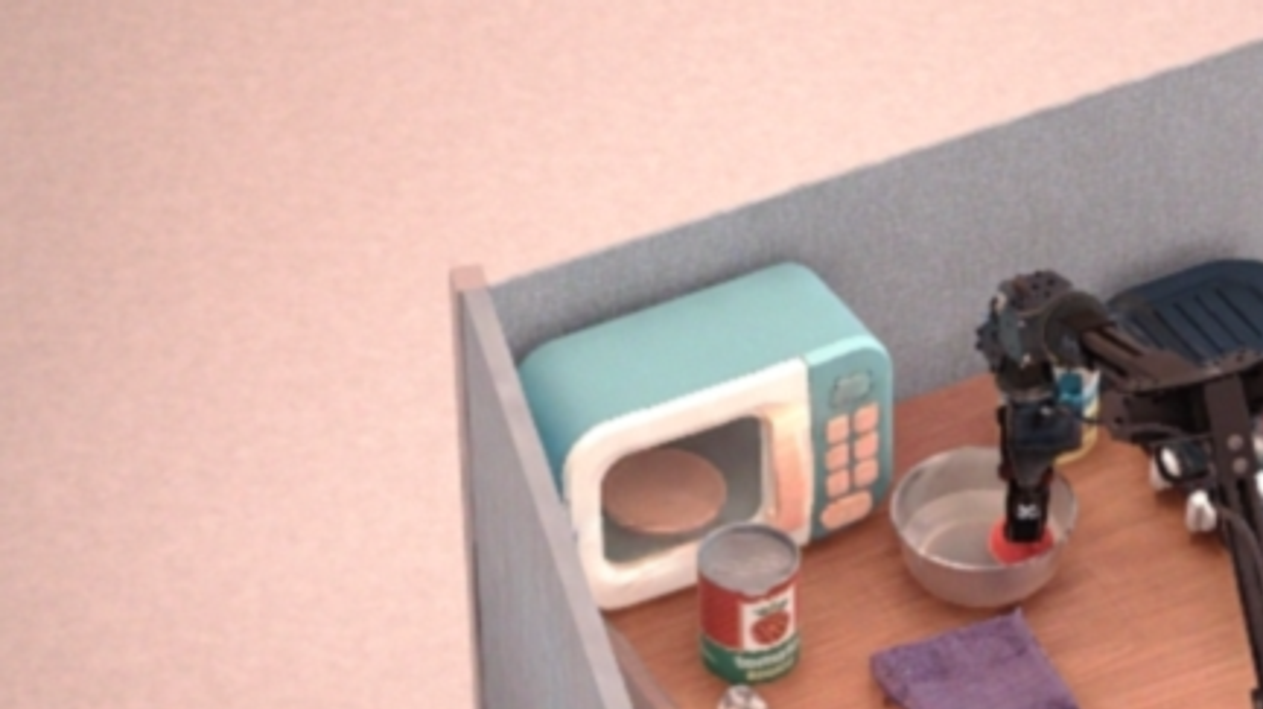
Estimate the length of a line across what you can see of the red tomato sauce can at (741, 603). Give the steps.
Physical span ~ 6.4 cm
Edges: (697, 605), (798, 602)
Apparent span = sqrt((798 - 697)**2 + (605 - 602)**2) = 101 px
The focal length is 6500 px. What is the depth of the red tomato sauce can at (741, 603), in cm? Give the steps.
Depth = focal length * physical span / apparent span = 6500 * 6.4 / 101 = 411.9 cm
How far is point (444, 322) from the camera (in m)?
5.54
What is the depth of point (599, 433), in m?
4.09
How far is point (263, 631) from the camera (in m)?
5.24
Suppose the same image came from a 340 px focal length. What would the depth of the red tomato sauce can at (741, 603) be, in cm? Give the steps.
Depth = focal length * physical span / apparent span = 340 * 6.4 / 101 = 21.5 cm
